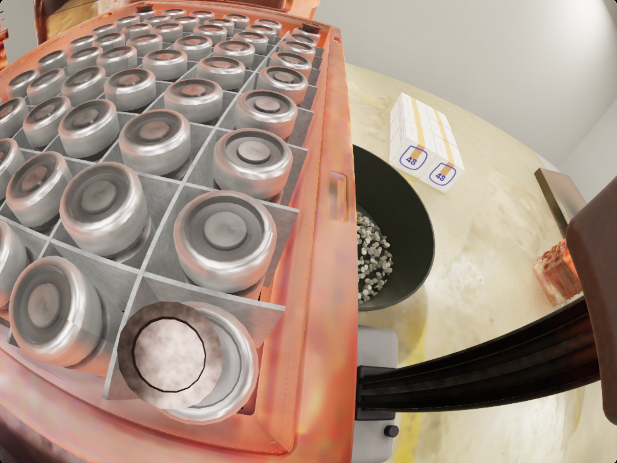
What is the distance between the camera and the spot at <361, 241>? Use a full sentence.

The distance from the camera to the spot at <361, 241> is 1138 millimeters.

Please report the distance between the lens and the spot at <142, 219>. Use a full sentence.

Seen from the camera, the spot at <142, 219> lies at a depth of 80 millimeters.

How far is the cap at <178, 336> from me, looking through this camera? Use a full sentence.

The cap at <178, 336> is at a depth of 49 millimeters.

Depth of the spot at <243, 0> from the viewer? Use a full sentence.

From the lens, the spot at <243, 0> is about 282 millimeters away.

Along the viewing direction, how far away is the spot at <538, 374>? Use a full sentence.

In this image, the depth of the spot at <538, 374> is roughly 199 millimeters.

